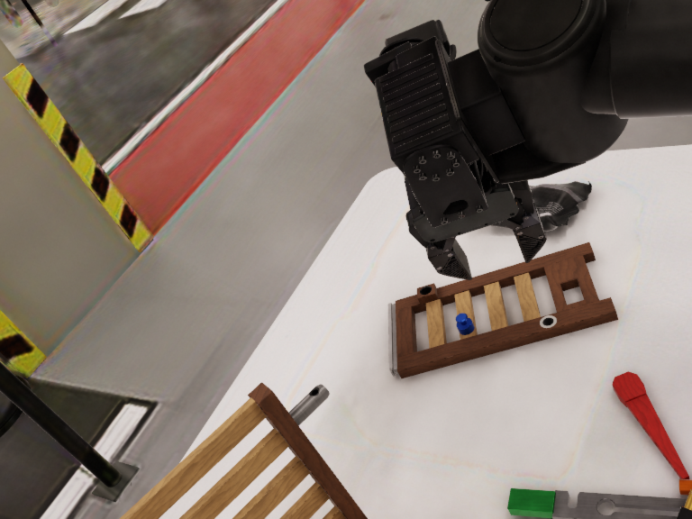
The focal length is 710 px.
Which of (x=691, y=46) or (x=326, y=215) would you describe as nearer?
(x=691, y=46)

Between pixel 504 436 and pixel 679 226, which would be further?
pixel 679 226

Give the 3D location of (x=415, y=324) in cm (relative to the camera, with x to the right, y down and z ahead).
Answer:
(7.4, 6.9, 75.6)

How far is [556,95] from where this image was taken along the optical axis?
1.339 ft

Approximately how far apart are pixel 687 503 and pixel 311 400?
0.878ft

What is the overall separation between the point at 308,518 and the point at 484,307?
0.315 m

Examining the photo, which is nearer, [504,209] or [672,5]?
[672,5]

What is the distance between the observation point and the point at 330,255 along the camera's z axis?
922mm

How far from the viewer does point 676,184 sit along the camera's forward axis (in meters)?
0.750

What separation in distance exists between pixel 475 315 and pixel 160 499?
398mm

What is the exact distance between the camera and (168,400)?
6.855 feet

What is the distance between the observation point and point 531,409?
2.018 ft

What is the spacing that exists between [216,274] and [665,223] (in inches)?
77.15

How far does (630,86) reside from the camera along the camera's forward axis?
39.0cm

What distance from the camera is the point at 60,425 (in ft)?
5.764

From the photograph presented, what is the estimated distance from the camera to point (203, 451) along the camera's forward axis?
0.433m

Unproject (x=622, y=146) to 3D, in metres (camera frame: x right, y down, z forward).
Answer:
(0.820, -0.336, 2.099)

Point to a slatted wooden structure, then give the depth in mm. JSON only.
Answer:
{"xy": [233, 427], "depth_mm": 442}
